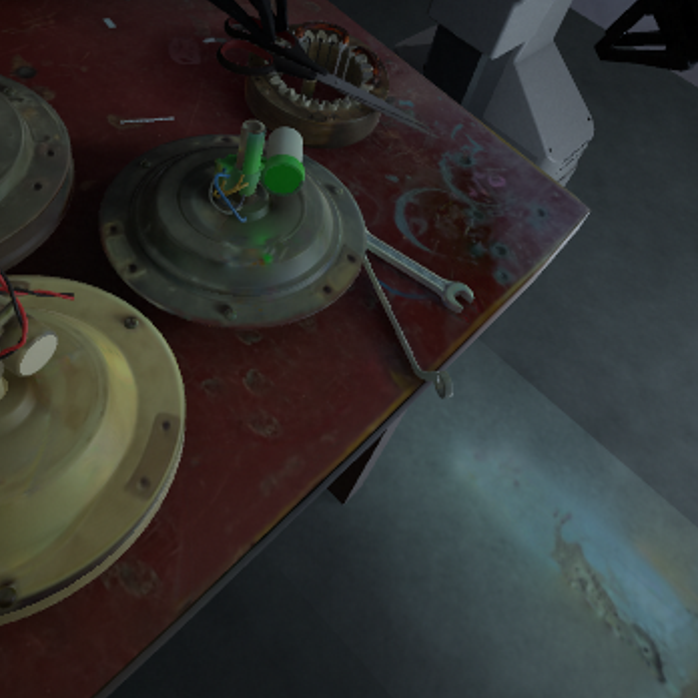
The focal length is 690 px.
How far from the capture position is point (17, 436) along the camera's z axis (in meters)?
0.390

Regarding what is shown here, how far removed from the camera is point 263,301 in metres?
0.493

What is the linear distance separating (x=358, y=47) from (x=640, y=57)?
28.5 cm

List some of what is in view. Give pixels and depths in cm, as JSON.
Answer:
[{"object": "brown motor stator", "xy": [339, 117], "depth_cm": 63.1}]

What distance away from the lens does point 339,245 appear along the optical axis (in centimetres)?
53.8

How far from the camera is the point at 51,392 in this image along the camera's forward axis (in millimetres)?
407

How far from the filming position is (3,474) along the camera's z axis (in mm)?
380

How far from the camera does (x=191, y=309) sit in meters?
0.478

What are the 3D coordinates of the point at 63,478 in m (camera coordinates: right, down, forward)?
(-0.149, 0.061, 0.388)

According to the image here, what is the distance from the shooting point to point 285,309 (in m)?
0.495

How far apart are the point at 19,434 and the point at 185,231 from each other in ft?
0.563

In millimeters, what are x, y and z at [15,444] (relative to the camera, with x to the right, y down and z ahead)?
(-176, 44, 388)

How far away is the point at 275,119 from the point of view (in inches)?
25.00

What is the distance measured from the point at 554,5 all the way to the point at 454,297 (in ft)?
3.360
